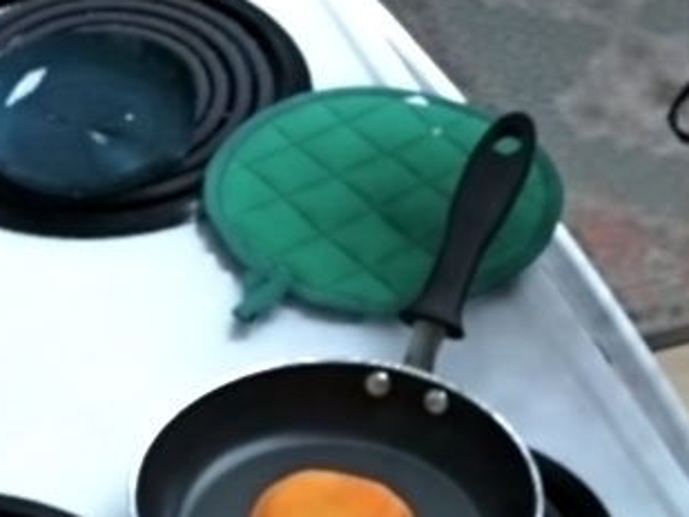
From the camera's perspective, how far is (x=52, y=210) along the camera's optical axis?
254.2 cm

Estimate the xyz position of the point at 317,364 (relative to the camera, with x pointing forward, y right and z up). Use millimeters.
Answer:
(2363, -14, -54)

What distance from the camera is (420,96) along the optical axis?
8.516 feet

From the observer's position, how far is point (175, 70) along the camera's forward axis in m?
2.582

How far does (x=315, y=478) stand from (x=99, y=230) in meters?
0.252

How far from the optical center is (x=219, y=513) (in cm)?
232.4

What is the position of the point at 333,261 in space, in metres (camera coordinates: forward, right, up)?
(2.483, -0.006, -0.002)

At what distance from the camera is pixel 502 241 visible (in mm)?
2496

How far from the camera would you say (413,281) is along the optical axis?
8.108ft

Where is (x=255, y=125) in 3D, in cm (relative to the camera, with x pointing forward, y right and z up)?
(256.4, -5.0, 7.4)

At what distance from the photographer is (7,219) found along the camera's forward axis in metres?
2.518

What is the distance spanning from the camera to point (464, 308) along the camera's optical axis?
246.7 cm

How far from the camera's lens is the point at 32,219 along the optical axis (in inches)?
99.09
